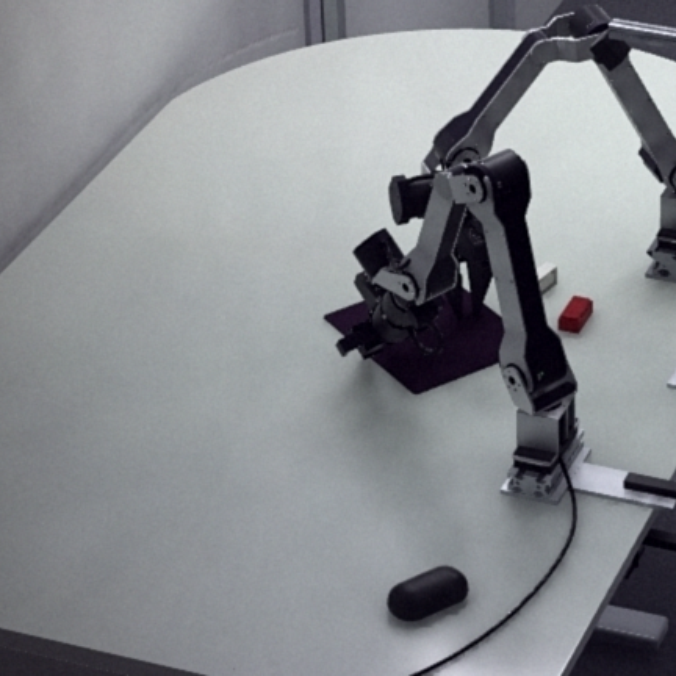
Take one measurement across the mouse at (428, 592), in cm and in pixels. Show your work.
Physical size ~ 10.5 cm
Edges: (389, 610), (466, 577)
Size in pixels = sqrt((466 - 389)**2 + (610 - 577)**2) = 84 px
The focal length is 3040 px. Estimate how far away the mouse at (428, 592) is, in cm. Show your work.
Distance = focal length * physical size / size in pixels = 3040 * 10.5 / 84 = 380.0 cm
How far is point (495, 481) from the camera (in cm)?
398.6
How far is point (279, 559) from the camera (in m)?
3.838
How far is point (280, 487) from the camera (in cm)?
397.3
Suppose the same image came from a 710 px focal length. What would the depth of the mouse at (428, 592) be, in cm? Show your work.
Distance = focal length * physical size / size in pixels = 710 * 10.5 / 84 = 88.8 cm
